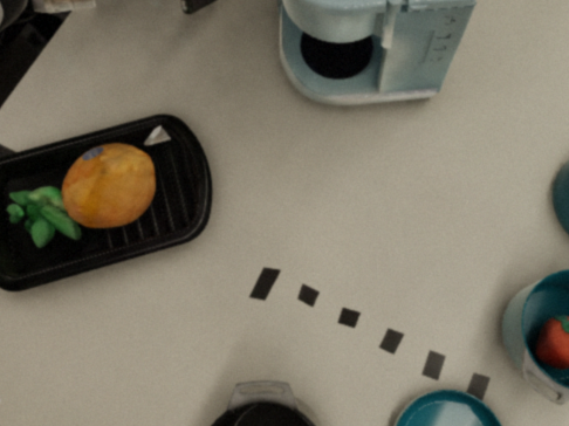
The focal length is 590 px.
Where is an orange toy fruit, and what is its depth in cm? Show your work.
Location: (114, 172)
Opposite edges: (9, 217), (154, 172)
Size in the image = √((154 - 9)² + (217 - 172)²) = 152 px
Real size ≈ 16.2 cm
Distance = focal length × real size / size in the image = 590 × 16.2 / 152 = 62.9 cm
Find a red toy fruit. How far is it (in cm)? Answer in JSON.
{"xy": [568, 338], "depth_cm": 57.5}
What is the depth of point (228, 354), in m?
0.620
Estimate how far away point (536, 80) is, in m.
0.717
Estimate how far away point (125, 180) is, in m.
0.593
